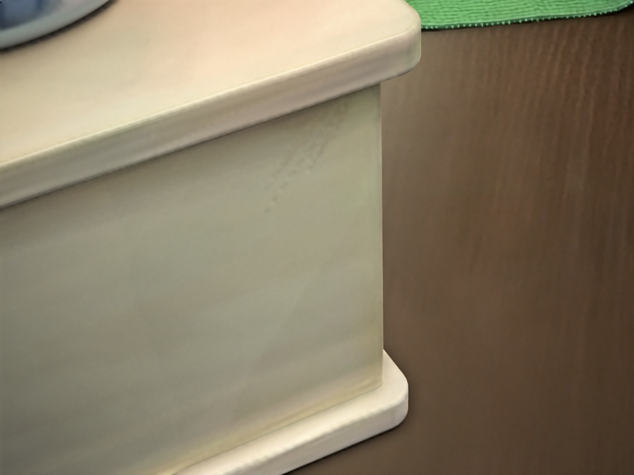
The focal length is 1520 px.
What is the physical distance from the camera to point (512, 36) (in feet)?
1.57

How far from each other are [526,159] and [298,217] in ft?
0.46

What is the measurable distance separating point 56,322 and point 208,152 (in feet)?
0.15

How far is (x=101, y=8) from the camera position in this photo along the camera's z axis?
29.5cm

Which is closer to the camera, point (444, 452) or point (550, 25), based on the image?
point (444, 452)

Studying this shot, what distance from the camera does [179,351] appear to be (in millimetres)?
316

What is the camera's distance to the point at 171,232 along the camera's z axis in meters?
0.29

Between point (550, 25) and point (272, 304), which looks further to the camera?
point (550, 25)

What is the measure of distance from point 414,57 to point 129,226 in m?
0.06

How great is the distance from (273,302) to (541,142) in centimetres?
14.4

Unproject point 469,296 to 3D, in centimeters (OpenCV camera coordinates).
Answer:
(3.9, 1.5, 39.1)

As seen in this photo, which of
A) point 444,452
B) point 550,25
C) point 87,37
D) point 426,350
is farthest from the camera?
point 550,25

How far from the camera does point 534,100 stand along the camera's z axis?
453 mm

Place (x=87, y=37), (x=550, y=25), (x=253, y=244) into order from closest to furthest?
(x=87, y=37)
(x=253, y=244)
(x=550, y=25)

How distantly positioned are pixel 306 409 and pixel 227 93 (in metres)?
0.10

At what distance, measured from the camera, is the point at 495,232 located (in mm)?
409

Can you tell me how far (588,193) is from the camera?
42.0 cm

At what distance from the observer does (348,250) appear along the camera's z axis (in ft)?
1.06

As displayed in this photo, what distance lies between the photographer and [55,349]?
0.980 ft

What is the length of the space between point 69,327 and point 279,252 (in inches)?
1.81

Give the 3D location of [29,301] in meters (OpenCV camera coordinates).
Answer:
(-0.054, 0.012, 0.288)

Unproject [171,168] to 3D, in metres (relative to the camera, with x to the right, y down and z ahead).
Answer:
(-0.027, -0.013, 0.285)

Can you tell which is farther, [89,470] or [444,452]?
[444,452]
